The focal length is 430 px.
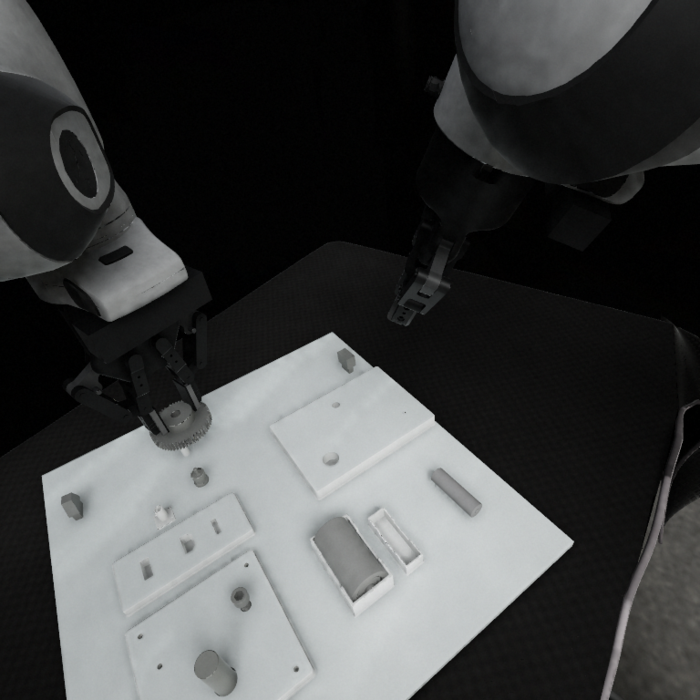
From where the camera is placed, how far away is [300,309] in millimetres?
686

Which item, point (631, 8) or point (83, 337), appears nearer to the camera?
point (631, 8)

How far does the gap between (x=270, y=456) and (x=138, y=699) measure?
0.217 metres

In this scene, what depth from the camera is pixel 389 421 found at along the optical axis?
467 mm

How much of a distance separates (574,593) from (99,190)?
431 mm

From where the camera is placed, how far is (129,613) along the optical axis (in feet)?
1.173

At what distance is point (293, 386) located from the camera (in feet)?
1.784

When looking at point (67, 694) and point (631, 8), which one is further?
point (67, 694)

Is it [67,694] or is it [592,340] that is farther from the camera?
[592,340]

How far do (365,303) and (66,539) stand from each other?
18.58 inches

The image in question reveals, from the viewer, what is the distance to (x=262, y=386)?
55.1 centimetres

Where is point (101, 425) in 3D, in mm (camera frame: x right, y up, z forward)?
(-307, -93, 536)

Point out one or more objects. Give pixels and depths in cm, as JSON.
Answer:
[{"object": "thick grey cylinder", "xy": [337, 547], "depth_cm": 34.9}, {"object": "large grey gear", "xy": [178, 421], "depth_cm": 44.3}, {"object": "thin grey rod", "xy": [464, 499], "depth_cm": 38.7}, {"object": "grey peg", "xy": [212, 674], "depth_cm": 27.8}]

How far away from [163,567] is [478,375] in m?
0.388

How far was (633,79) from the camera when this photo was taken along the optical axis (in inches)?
4.04

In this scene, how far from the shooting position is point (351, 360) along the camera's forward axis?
0.537m

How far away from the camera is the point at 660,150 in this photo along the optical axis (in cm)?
11.5

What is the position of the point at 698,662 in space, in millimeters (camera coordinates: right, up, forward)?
(741, -663, 922)
